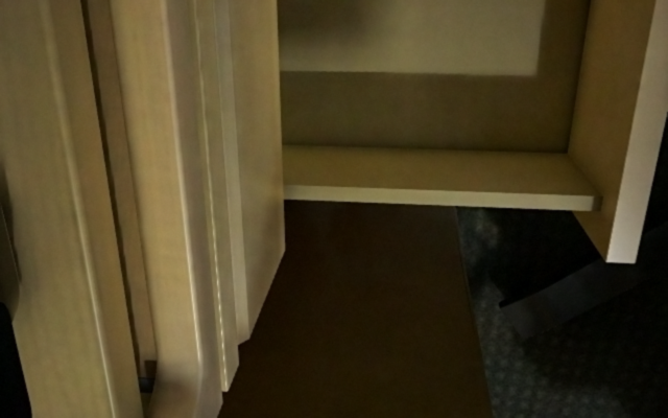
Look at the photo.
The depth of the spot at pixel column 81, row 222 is 0.19 meters.
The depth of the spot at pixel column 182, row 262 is 0.23 meters.
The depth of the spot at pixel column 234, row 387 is 0.44 meters.
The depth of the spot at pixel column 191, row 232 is 0.22 meters.
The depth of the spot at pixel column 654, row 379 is 1.02 meters.
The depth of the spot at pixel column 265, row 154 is 0.34 meters.
